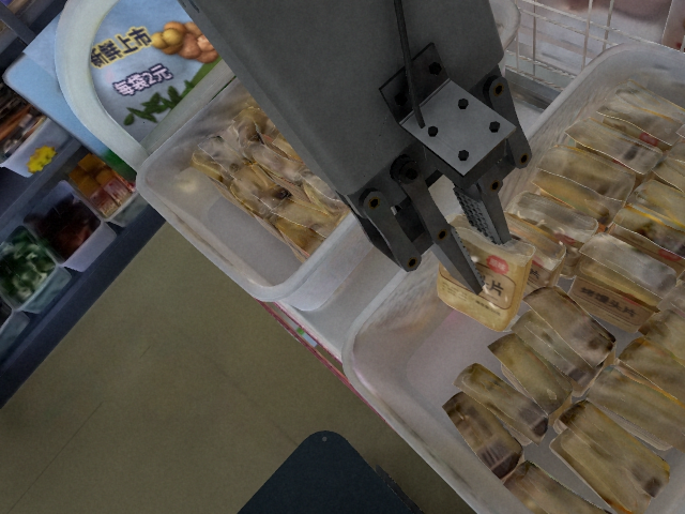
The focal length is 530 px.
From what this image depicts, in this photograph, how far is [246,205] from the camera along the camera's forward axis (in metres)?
0.444

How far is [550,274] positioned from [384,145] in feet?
0.648

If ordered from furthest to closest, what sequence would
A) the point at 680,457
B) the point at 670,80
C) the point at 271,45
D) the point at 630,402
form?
the point at 670,80 → the point at 680,457 → the point at 630,402 → the point at 271,45

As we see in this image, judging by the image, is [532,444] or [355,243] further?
[355,243]

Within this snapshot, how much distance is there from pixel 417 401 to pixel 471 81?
25.2cm

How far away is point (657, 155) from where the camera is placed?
346 millimetres

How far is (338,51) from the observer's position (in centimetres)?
18.5

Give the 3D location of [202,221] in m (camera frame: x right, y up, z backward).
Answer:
(-0.140, 0.036, -0.533)

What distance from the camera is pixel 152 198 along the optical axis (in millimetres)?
459

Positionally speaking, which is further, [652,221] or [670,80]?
[670,80]

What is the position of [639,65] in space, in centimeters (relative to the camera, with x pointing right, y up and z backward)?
(21.3, 13.7, -38.1)

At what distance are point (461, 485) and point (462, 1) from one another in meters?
0.241

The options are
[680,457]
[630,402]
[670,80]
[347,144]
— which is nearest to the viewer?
[347,144]

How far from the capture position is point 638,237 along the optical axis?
34.1 cm

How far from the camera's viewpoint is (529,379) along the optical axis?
0.323 metres

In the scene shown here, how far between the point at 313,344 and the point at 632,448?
93.1 cm

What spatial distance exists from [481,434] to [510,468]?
0.024m

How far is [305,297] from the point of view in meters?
0.419

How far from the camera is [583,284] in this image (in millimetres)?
353

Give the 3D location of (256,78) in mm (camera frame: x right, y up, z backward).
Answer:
(-29, 60, -180)

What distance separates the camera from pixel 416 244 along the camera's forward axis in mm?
261

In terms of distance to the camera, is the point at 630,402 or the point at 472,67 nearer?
the point at 472,67

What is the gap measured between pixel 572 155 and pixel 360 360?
200 mm
